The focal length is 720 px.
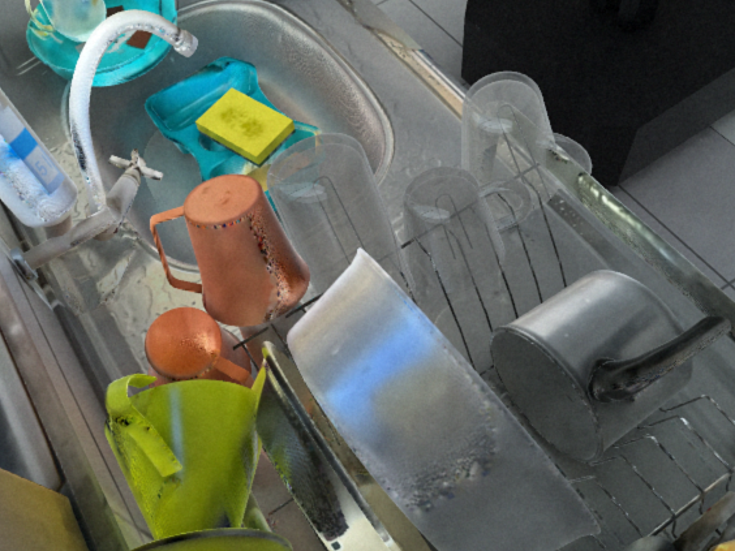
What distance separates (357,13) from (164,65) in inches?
11.17

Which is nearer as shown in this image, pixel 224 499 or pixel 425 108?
pixel 224 499

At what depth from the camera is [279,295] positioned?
1.710ft

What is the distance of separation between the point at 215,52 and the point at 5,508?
0.802 metres

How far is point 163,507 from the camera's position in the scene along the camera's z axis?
40.2 cm

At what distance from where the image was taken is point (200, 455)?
41.1 cm

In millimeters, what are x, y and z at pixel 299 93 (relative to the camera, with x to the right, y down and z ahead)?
(-97, -256, 1016)

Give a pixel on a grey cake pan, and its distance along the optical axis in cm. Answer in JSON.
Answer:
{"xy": [396, 361], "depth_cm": 37.6}

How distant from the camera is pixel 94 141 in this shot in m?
0.939

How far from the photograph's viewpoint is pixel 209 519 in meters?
0.401

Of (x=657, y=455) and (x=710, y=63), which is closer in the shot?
(x=657, y=455)

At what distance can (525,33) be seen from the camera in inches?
72.66

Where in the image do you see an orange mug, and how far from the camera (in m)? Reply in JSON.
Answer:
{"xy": [236, 266], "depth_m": 0.495}

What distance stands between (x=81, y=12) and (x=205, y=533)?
0.763m

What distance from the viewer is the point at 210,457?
41.3cm

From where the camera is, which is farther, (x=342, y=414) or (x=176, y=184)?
(x=176, y=184)

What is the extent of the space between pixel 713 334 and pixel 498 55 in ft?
4.881

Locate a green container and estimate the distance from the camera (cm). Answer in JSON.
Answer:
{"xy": [192, 435], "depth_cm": 41.4}

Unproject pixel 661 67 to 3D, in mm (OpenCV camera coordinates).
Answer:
(695, -493, 1752)

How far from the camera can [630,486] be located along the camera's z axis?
60.8 centimetres

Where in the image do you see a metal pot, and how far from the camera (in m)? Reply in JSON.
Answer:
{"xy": [624, 343], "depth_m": 0.537}
